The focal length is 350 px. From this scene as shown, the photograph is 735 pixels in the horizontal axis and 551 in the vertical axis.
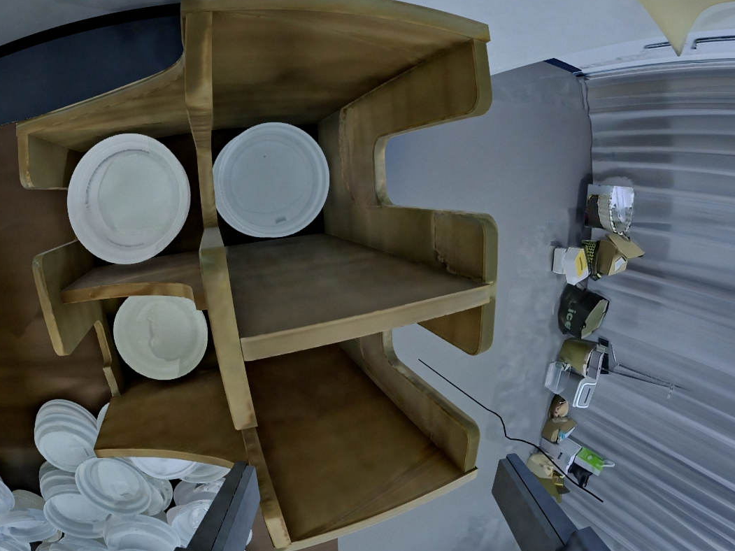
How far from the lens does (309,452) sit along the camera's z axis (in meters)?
0.195

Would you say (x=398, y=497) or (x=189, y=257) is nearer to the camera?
(x=398, y=497)

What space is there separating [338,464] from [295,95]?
8.68 inches

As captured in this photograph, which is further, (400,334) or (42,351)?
(400,334)

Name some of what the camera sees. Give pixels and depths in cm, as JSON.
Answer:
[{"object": "white lid", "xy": [108, 479], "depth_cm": 24.4}]

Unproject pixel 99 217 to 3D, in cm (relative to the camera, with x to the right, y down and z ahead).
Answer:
(-19.3, -4.2, 20.3)

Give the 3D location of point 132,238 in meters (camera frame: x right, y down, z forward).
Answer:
(-0.169, -0.027, 0.215)

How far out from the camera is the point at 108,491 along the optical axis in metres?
0.245

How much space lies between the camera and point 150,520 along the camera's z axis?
25.1 cm

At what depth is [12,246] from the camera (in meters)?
0.200

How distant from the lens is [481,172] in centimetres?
171.0

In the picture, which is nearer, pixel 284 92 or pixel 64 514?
pixel 284 92

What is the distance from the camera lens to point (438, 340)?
1.812 m

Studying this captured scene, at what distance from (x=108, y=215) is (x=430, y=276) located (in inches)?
8.74

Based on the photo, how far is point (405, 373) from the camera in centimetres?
22.4

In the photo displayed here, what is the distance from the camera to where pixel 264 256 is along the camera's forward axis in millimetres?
228

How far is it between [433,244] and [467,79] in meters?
0.079

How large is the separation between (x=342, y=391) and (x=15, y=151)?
1.170ft
